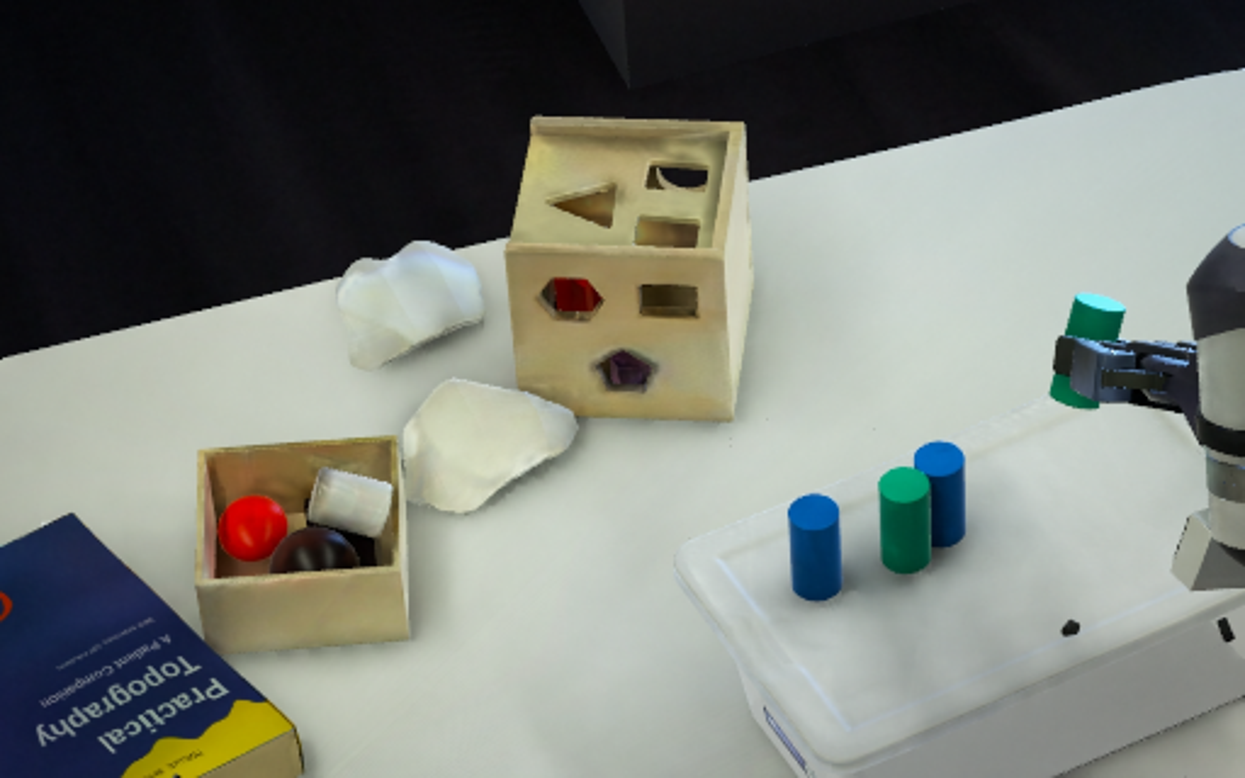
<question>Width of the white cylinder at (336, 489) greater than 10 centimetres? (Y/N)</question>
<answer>N</answer>
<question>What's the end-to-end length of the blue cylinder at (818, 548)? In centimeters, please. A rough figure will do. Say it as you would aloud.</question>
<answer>six centimetres</answer>
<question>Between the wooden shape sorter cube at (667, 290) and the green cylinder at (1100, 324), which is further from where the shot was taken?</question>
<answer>the wooden shape sorter cube</answer>
